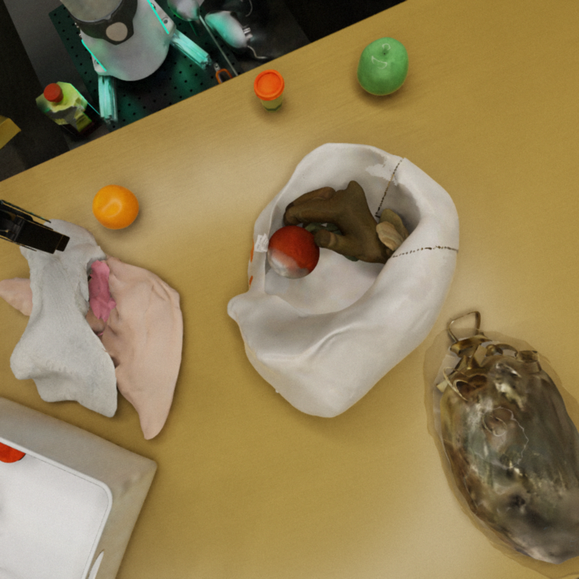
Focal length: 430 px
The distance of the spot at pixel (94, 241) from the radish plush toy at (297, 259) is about 36.3 centimeters.
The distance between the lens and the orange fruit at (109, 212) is 70.1 centimeters.
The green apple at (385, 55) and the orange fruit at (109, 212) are 50.2 centimeters apart.
